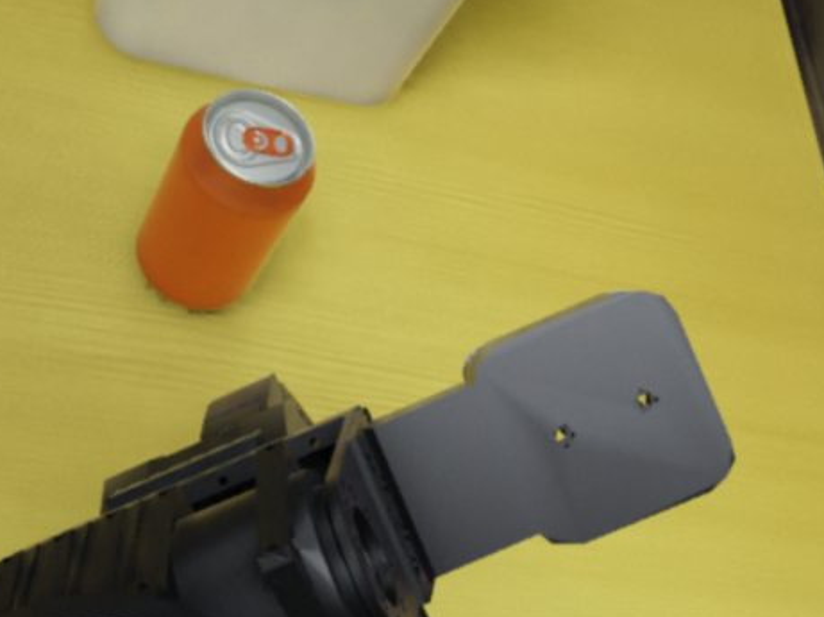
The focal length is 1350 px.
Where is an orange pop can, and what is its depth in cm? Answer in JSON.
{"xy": [220, 190], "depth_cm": 61.1}
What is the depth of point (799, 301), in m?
0.846
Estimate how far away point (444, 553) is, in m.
0.300
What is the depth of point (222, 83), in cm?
78.2
